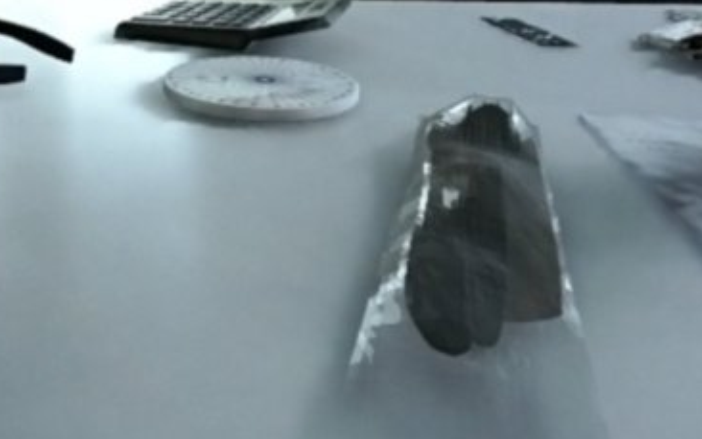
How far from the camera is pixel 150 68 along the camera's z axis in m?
0.41

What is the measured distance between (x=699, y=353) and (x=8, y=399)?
0.568 ft

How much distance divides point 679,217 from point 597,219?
0.100 feet

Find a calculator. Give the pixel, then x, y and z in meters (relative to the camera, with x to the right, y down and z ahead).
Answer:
(223, 29), at (-0.083, -0.122, 0.460)

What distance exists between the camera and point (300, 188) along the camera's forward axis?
27.6 cm

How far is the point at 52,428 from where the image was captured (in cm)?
15.0

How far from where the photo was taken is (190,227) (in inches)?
9.40

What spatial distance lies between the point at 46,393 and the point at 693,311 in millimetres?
179

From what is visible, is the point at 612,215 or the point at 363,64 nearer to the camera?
the point at 612,215

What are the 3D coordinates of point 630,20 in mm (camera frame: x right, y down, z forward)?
(256, -186, 701)

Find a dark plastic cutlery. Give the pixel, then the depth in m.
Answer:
[474, 188], 0.243 m

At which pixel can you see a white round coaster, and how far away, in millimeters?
[234, 85], 367 millimeters

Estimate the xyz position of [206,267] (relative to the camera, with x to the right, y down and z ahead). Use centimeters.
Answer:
(-4.4, 1.4, 21.6)

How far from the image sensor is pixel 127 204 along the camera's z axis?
250 millimetres

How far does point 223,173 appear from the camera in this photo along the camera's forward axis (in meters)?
0.28

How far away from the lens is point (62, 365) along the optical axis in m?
0.17

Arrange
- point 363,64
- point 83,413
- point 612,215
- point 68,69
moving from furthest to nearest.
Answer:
point 363,64
point 68,69
point 612,215
point 83,413

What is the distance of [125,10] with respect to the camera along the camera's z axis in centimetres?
56.7

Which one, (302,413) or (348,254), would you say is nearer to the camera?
(302,413)

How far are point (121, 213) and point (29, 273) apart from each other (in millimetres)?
46
